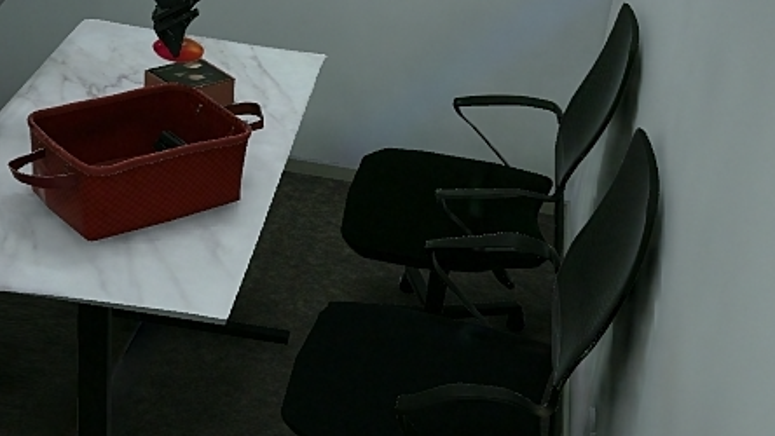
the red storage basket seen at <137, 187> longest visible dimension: 43 cm
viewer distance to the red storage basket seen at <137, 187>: 252 cm
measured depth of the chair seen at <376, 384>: 273 cm
